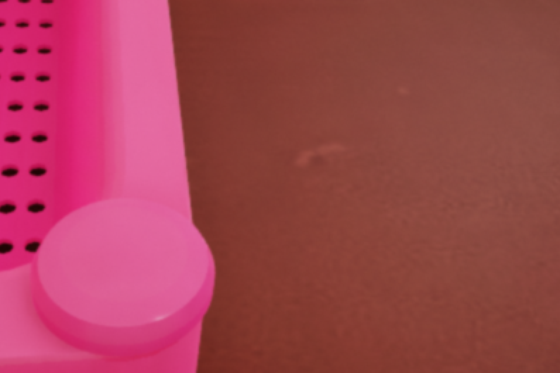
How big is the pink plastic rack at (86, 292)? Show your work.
Physical size ≈ 2.9 cm
Edge pixels: (29, 277), (214, 277)
Apparent size = 214 - 29 = 185 px
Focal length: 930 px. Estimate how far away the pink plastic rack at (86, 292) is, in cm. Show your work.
Distance = focal length · physical size / apparent size = 930 · 2.9 / 185 = 14.6 cm
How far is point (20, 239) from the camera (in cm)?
23.1
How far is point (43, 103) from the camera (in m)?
0.271
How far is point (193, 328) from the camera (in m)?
0.154
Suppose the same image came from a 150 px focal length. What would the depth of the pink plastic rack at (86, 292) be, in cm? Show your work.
Distance = focal length · physical size / apparent size = 150 · 2.9 / 185 = 2.4 cm
